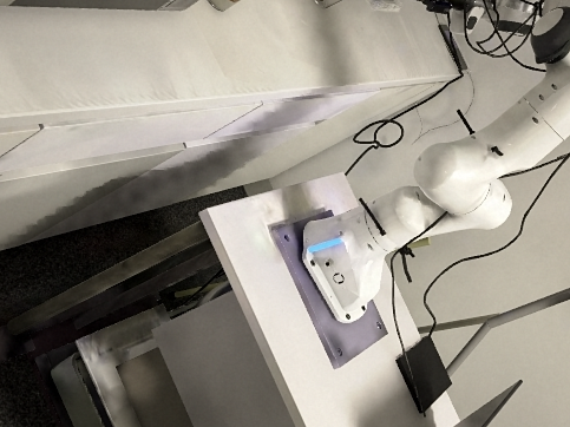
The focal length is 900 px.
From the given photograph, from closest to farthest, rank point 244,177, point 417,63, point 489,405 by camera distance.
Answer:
point 489,405 < point 417,63 < point 244,177

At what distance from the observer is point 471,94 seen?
274.7cm

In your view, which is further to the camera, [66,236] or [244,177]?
[244,177]

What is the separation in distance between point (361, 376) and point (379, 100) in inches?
34.15

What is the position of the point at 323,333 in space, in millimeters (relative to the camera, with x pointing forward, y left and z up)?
(1766, -76, -234)

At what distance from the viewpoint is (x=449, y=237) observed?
112.37 inches

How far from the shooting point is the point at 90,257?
2.407 m

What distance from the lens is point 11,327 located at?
2.008 metres

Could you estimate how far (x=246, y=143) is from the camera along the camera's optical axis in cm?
209.8

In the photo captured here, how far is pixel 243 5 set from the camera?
167.4cm

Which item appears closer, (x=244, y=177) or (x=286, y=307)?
(x=286, y=307)

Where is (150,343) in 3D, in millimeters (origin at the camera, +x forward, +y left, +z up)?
(2011, 299, -290)

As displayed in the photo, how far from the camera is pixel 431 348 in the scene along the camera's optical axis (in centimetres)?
212.6

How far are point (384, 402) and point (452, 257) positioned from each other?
42.21 inches

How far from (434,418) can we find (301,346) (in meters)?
0.482

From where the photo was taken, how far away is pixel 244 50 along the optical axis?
1606 mm

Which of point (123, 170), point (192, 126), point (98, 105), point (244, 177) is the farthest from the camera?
point (244, 177)

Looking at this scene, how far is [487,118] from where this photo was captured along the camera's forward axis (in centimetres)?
273.5

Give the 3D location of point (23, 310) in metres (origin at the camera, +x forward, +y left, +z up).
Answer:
(2.150, 0.622, -0.231)

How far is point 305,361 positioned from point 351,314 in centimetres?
18.9

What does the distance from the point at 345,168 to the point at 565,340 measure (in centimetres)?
88.1

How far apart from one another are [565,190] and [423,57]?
2.062 feet

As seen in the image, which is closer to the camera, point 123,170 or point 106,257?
point 123,170
